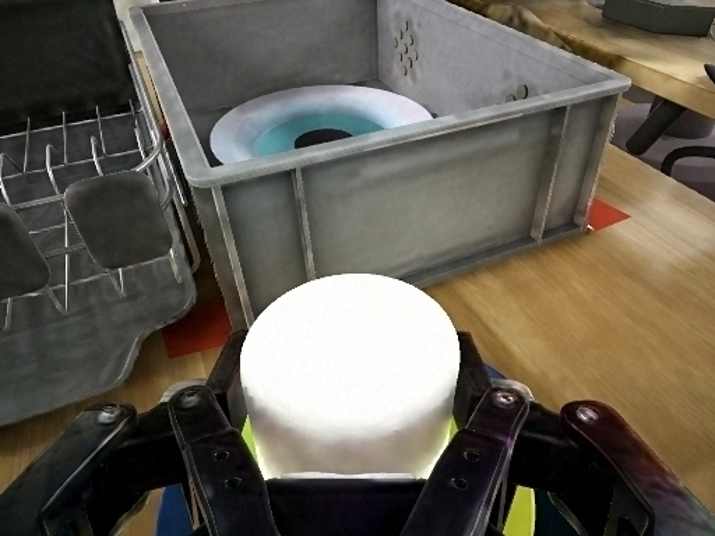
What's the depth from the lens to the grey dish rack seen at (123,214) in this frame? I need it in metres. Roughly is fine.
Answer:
About 0.25 metres.
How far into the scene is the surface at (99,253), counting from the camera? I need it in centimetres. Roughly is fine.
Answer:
About 26 centimetres.
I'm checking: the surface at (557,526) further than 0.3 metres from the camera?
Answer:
No.
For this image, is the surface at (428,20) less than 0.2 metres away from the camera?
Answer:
No.
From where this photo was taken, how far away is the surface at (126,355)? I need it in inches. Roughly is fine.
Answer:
About 12 inches.
